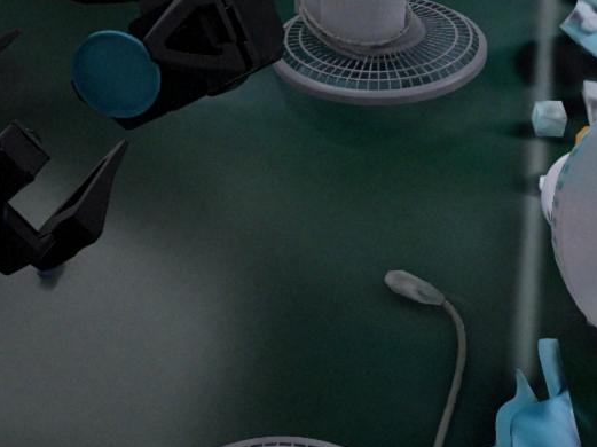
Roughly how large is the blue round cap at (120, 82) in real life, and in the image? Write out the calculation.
Real size ≈ 5.8 cm
Opposite edges: (88, 37), (142, 112)
Size in the image = √((142 - 88)² + (112 - 37)²) = 92 px
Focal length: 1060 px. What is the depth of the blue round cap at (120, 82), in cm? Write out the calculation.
Distance = focal length · real size / size in the image = 1060 · 5.8 / 92 = 66.8 cm
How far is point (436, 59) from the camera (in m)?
1.036
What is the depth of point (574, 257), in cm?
77.0
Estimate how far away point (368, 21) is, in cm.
103.1
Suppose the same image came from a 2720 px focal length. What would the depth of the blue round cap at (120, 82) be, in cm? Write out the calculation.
Distance = focal length · real size / size in the image = 2720 · 5.8 / 92 = 171.5 cm
